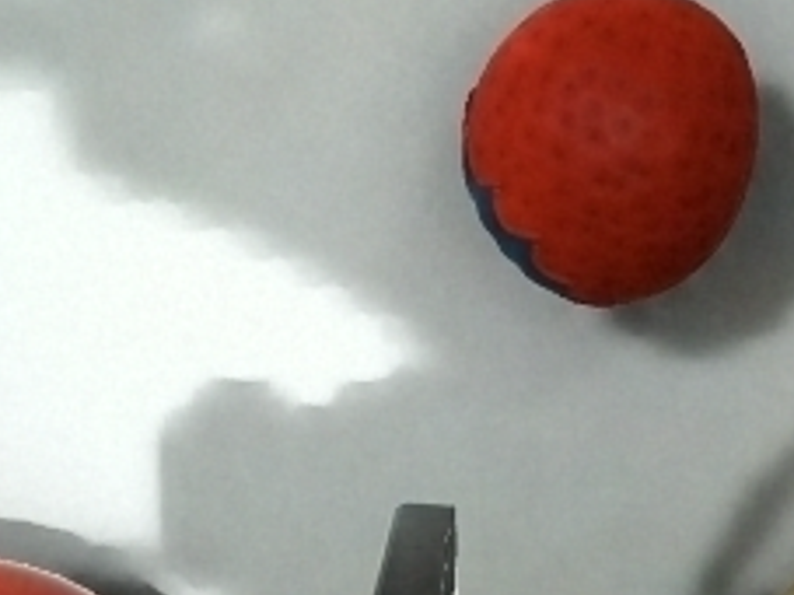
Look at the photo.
The real-world width of the small red fruit at (652, 75) is close to 4 centimetres.
Along the camera's viewing axis, the small red fruit at (652, 75) is 20 centimetres out.
